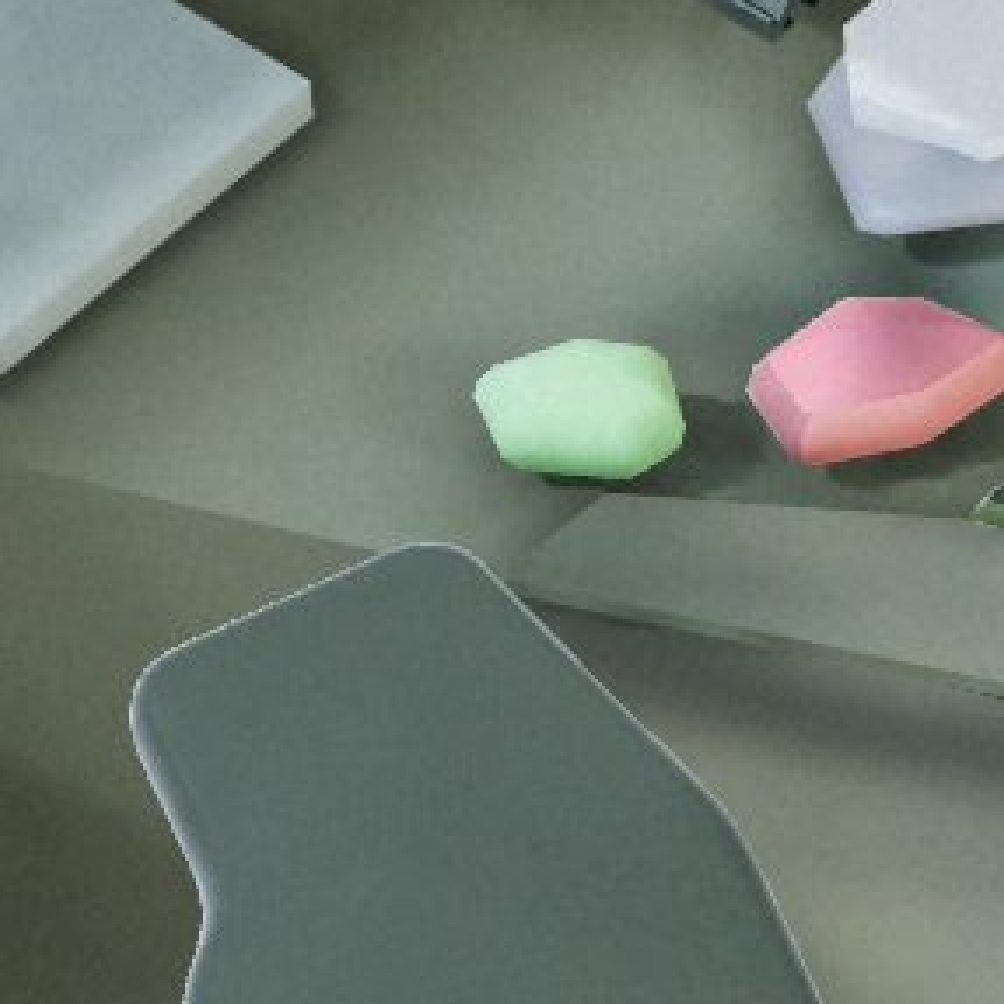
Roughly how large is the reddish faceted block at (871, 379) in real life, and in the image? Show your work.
True size ≈ 4.8 cm
Edges: (780, 440), (965, 317)
Size in the image = √((965 − 780)² + (440 − 317)²) = 222 px
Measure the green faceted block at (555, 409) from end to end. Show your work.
True size ≈ 4.2 cm
Edges: (480, 409), (677, 409)
Size in the image = 677 − 480 = 197 px
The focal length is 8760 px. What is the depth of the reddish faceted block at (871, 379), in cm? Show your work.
Distance = focal length × true size ÷ size in the image = 8760 × 4.8 ÷ 222 = 189.4 cm
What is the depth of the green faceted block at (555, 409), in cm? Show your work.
Distance = focal length × true size ÷ size in the image = 8760 × 4.2 ÷ 197 = 186.8 cm
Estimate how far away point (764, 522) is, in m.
1.855
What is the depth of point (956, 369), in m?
1.859
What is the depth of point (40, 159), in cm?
191.6
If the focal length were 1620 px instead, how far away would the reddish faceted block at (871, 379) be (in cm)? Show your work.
Distance = focal length × true size ÷ size in the image = 1620 × 4.8 ÷ 222 = 35.0 cm
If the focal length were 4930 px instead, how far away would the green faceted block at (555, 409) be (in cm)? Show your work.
Distance = focal length × true size ÷ size in the image = 4930 × 4.2 ÷ 197 = 105.1 cm
